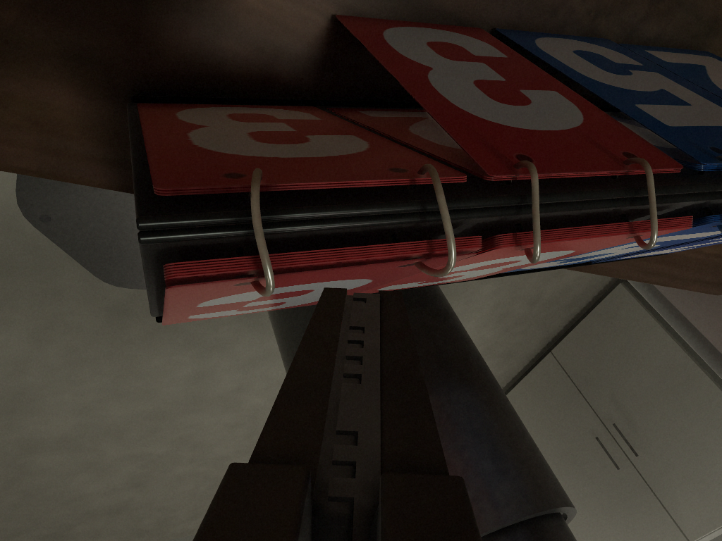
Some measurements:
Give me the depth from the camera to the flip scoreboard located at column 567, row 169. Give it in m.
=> 0.155 meters
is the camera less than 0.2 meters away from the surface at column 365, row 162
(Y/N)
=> Y
